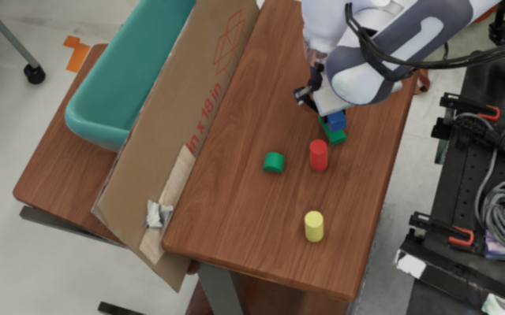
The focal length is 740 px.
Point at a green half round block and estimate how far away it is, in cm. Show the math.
Location: (272, 165)
Endpoints: (264, 160), (283, 164)
Apparent size = √((283 - 264)² + (164 - 160)²) = 19 px
Physical size ≈ 3.6 cm
Distance = focal length × physical size / apparent size = 740 × 3.6 / 19 = 140.2 cm
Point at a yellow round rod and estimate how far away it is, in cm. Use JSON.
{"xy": [314, 227], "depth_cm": 121.4}
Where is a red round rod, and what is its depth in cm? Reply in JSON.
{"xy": [317, 160], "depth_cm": 130.1}
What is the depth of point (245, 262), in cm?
125.7
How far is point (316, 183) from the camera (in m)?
1.32
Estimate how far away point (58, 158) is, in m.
1.57
